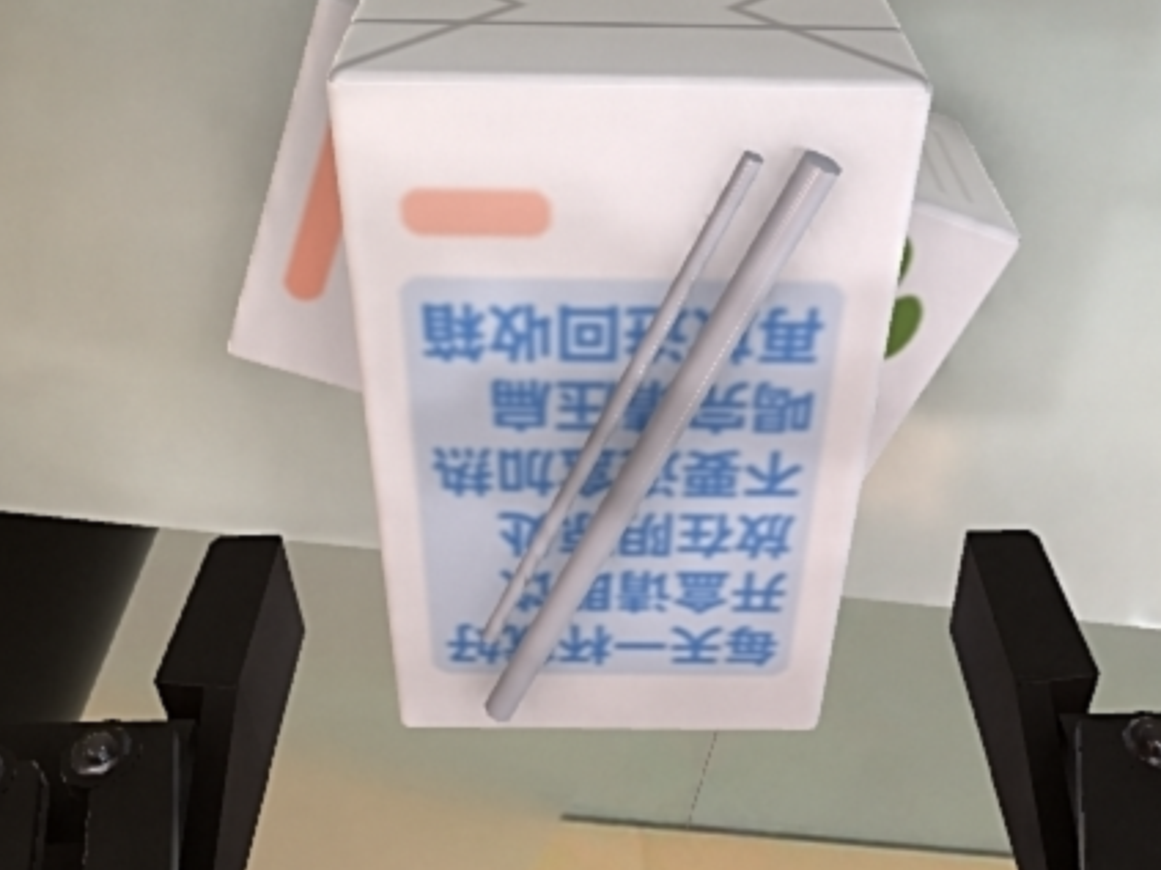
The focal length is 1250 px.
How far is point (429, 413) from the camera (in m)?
0.150
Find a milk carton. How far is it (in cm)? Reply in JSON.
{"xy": [660, 163], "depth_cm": 13.1}
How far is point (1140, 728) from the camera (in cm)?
10.6
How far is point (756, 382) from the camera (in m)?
0.148
